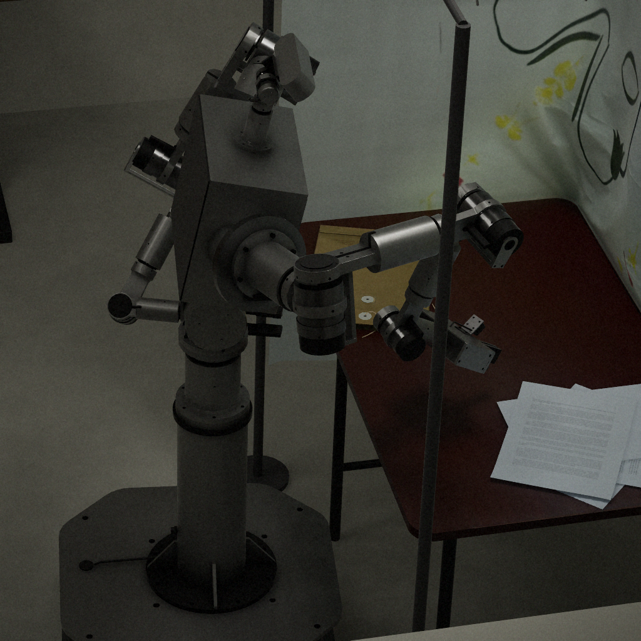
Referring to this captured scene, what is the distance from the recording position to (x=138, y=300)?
463.9cm

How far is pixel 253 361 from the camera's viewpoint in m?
5.804

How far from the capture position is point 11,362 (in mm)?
5767

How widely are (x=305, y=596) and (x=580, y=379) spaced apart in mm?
668

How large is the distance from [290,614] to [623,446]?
727 millimetres

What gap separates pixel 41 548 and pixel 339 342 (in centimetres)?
153.4

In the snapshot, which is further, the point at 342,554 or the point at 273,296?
the point at 342,554

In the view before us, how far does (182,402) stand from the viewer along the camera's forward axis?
4459 mm

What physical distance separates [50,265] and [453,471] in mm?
2074

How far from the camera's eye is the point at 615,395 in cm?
447.5

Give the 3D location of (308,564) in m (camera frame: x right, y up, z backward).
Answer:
(-0.023, -0.469, -4.733)

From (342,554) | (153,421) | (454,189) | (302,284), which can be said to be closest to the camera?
(454,189)

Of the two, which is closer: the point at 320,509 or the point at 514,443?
the point at 514,443

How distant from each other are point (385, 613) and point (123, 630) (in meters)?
0.725

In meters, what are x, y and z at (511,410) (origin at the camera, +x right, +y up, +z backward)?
(0.344, -0.161, -4.427)

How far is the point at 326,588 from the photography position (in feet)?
15.343

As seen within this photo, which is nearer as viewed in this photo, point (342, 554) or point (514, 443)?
point (514, 443)

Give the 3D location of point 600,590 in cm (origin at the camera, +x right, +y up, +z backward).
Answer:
(58.8, -56.7, -516.8)

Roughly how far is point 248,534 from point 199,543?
8.31 inches

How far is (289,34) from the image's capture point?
414.4 cm

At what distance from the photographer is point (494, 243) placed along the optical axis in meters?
3.948

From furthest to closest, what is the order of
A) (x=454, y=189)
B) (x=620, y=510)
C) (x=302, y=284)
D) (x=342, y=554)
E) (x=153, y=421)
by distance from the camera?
1. (x=153, y=421)
2. (x=342, y=554)
3. (x=620, y=510)
4. (x=302, y=284)
5. (x=454, y=189)

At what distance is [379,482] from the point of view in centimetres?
544.1
